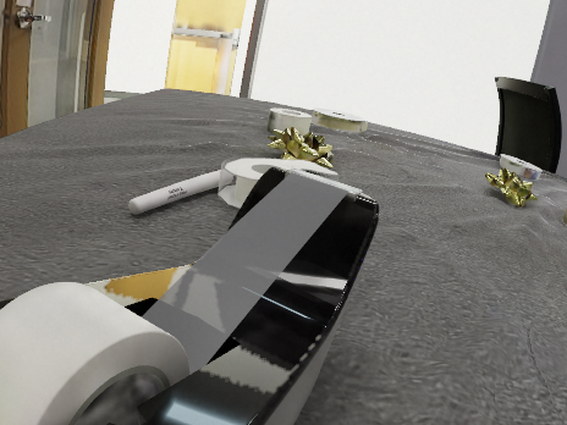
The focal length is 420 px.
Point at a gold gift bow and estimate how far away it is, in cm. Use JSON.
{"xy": [317, 149], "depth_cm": 39.9}
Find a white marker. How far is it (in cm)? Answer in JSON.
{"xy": [181, 188], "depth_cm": 25.5}
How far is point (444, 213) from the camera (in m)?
0.349
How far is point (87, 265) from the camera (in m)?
0.180
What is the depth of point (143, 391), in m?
0.064
